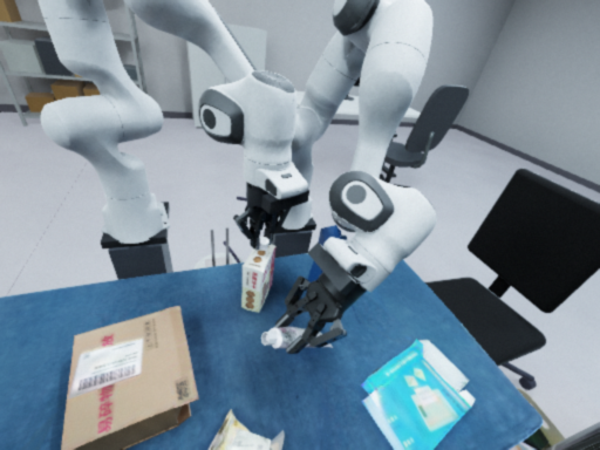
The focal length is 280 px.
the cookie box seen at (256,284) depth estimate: 25.3 inches
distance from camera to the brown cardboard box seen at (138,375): 18.9 inches
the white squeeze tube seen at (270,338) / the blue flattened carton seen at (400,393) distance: 13.2 inches
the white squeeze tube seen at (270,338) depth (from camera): 17.9 inches
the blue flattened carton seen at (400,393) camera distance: 22.9 inches
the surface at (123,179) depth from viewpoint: 28.0 inches
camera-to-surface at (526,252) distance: 42.9 inches
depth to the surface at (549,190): 39.5 inches
